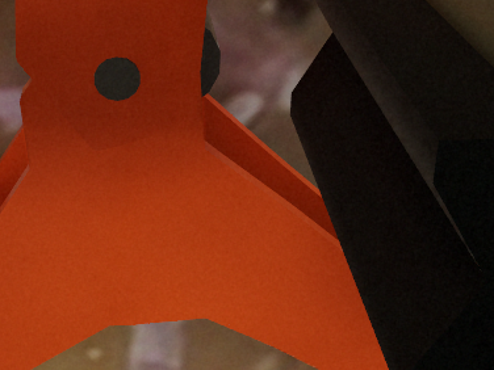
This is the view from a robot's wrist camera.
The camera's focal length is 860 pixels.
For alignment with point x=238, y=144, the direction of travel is right.
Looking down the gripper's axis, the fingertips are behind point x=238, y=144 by 1.1 cm.
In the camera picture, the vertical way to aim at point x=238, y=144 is down.
